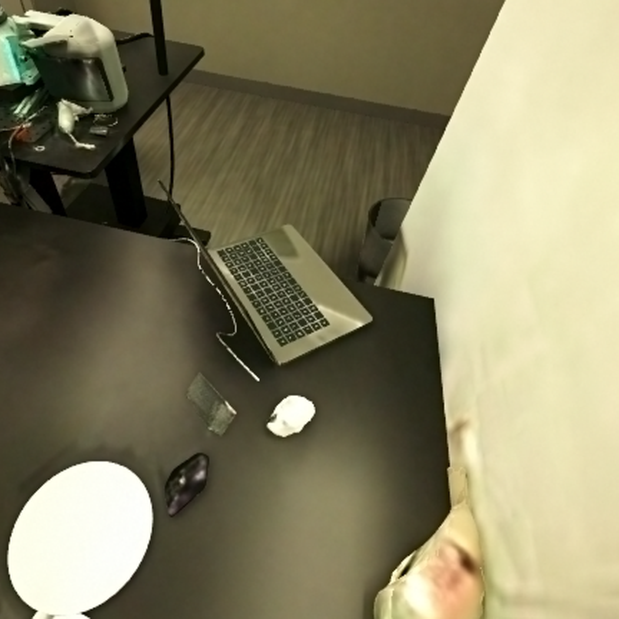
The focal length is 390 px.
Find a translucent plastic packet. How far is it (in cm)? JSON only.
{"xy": [211, 404], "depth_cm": 61.6}
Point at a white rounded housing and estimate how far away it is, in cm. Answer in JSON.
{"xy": [89, 48], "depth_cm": 77.8}
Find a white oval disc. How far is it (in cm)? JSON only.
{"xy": [112, 517], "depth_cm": 50.6}
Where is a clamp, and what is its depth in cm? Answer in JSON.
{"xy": [17, 191], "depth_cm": 85.2}
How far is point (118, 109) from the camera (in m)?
0.963
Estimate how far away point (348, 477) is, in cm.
56.9
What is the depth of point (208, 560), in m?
0.491
